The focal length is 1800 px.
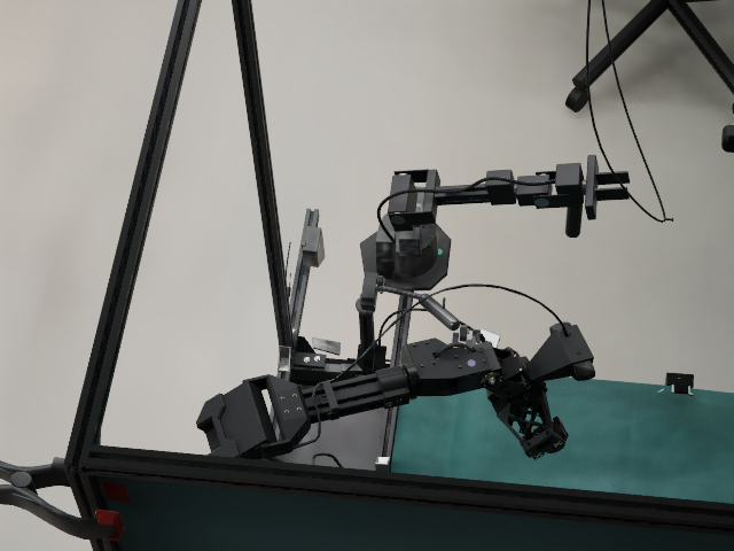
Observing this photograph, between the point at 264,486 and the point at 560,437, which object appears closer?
the point at 264,486

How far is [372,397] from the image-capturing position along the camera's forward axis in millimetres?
2234

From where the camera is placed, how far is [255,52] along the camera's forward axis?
220.5cm

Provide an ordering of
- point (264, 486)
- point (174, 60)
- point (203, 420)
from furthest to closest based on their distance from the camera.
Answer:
point (203, 420) > point (174, 60) > point (264, 486)

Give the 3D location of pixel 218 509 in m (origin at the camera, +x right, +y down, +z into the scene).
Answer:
(-0.133, 0.209, 1.615)

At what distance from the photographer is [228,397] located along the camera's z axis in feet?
7.326

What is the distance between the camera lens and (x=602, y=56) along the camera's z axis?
3.957 metres

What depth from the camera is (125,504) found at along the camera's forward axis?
1629 millimetres

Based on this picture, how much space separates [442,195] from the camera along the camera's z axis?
100.37 inches

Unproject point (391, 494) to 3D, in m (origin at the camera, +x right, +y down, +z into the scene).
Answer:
(0.021, 0.182, 1.501)

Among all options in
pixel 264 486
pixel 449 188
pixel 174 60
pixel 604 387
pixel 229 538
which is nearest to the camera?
pixel 264 486

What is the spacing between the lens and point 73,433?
154.3cm

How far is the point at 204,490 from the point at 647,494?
118.5cm

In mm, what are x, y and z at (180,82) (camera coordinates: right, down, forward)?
(-184, -191, 1784)

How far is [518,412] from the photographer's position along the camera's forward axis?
235.9cm

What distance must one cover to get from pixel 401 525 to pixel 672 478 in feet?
3.715

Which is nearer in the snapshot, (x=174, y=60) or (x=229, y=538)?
(x=229, y=538)

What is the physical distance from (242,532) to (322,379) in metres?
1.105

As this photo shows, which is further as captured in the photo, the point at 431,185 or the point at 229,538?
the point at 431,185

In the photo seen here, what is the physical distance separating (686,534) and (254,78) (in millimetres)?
932

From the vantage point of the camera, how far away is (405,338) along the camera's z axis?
2779mm

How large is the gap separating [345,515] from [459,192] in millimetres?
1013

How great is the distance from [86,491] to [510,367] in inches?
33.48
